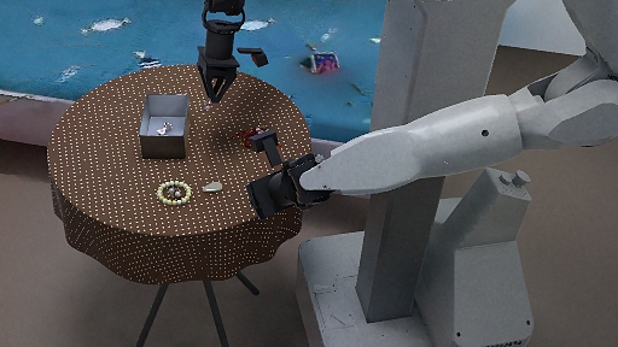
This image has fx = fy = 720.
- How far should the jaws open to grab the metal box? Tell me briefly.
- Close to 0.11 m.
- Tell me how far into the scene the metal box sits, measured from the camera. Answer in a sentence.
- It's about 1.67 m away.
